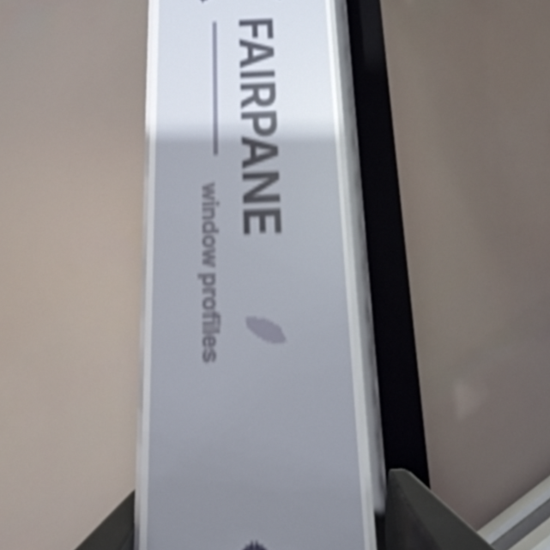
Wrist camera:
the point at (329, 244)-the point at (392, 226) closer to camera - The point at (329, 244).
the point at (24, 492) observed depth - 15.4 centimeters.
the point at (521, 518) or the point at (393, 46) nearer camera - The point at (521, 518).
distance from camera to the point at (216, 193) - 10.6 centimeters.
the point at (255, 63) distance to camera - 11.3 centimeters.
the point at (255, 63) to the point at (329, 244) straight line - 3.6 centimeters.
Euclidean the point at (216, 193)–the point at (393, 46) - 10.1 centimeters.
